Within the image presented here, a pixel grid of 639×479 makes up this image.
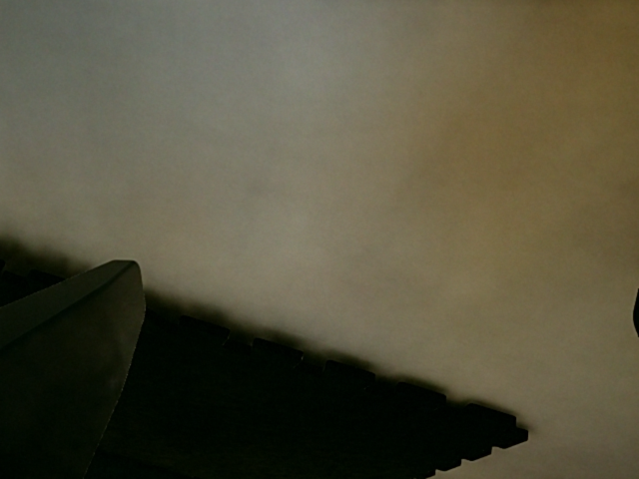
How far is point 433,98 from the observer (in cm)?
23.0

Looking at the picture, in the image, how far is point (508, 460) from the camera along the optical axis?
0.621 meters

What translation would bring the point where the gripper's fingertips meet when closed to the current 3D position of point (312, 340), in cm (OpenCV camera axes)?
(-1.7, 6.8, 38.2)

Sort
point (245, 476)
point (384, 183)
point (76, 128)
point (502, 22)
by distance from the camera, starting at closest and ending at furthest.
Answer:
point (502, 22)
point (384, 183)
point (76, 128)
point (245, 476)

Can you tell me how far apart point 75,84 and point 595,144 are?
218mm

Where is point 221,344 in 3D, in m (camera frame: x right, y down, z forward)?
(-0.075, 0.081, 0.494)

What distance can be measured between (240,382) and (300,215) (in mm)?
273

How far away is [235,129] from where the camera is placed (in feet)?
0.925

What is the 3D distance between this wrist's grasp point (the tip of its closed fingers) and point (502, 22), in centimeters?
12.1

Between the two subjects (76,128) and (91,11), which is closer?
(91,11)

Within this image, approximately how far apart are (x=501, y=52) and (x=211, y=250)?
243mm

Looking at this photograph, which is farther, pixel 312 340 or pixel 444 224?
pixel 312 340

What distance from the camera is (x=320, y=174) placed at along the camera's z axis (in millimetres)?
292

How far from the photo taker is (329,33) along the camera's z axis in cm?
21.8

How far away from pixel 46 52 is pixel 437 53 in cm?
16.8

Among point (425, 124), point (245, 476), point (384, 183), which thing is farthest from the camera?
point (245, 476)

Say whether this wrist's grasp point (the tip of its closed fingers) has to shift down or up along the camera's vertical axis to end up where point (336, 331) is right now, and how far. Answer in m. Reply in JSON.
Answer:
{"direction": "down", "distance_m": 0.056}

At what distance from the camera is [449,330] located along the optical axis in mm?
400

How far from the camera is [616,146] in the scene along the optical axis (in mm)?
224

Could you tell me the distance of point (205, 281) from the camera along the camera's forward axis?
1.477ft

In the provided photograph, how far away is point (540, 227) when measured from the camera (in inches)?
10.93

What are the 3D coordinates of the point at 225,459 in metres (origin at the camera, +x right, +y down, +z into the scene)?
(-0.122, 0.285, 0.835)

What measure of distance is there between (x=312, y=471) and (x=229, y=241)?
1.602 feet

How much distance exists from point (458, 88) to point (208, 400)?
0.482 metres

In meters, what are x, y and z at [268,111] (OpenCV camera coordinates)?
(-0.021, -0.052, 0.264)

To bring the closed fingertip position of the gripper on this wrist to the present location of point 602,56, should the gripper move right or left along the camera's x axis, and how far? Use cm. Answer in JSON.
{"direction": "right", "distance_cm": 7.4}

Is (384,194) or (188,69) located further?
(384,194)
